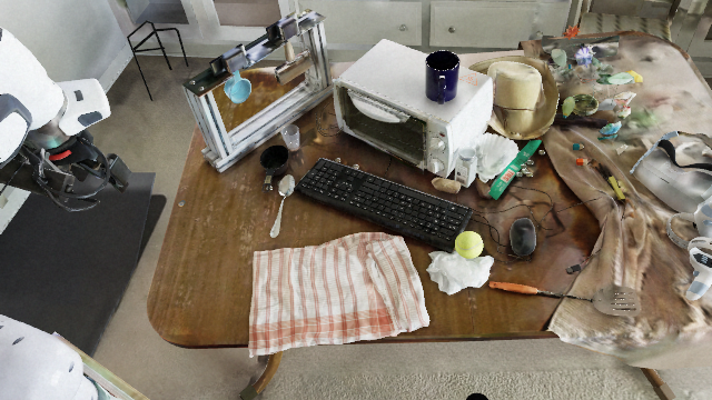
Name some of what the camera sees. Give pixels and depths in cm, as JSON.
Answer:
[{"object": "orange handled utensil", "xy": [605, 306], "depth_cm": 118.8}, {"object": "red striped towel", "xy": [294, 281], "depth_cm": 130.8}, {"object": "cream hat", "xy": [526, 109], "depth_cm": 150.4}, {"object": "vr headset", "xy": [694, 192], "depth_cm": 129.1}, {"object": "black keyboard", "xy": [442, 220], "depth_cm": 136.8}, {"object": "white toaster oven", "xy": [417, 126], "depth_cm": 135.8}]

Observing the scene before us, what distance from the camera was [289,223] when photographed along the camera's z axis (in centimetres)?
142.9

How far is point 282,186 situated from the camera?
1503 mm

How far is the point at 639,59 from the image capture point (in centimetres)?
171.1

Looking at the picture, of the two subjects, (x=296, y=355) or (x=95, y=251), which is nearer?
(x=296, y=355)

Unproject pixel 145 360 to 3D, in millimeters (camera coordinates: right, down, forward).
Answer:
(-800, 610, 2091)

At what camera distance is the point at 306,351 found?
2.057 m

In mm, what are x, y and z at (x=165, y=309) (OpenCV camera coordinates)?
(-450, 258, 1300)

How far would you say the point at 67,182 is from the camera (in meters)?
0.751

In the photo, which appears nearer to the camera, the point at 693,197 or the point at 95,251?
the point at 693,197

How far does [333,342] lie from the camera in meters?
1.201

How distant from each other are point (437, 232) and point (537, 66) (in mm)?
691

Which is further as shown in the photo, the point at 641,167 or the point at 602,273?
the point at 641,167

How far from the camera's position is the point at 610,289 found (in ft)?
3.943

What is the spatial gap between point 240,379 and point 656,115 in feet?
5.306

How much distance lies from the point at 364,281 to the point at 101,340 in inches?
54.56

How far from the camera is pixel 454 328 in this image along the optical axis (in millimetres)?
1204

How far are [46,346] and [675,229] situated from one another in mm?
1303
